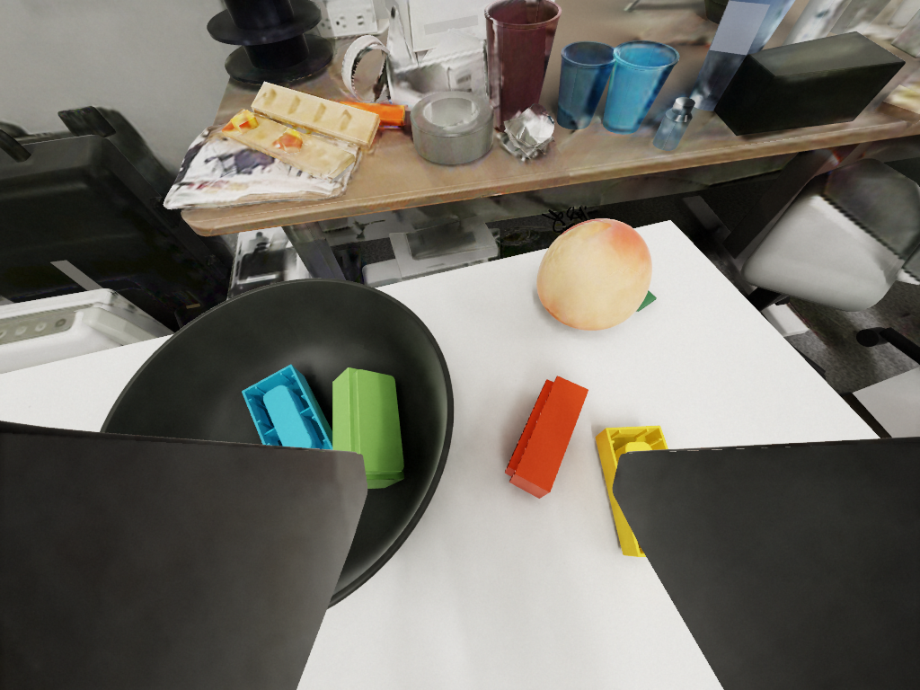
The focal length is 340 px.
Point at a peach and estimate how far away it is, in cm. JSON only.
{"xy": [605, 295], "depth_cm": 20.5}
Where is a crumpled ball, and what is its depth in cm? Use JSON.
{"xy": [528, 134], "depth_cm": 45.4}
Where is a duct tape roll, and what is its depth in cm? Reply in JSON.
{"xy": [442, 132], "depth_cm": 44.9}
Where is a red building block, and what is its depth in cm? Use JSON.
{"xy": [559, 424], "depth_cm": 18.9}
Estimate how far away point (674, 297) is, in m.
0.268
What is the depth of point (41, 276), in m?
0.857
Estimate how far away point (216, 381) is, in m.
0.211
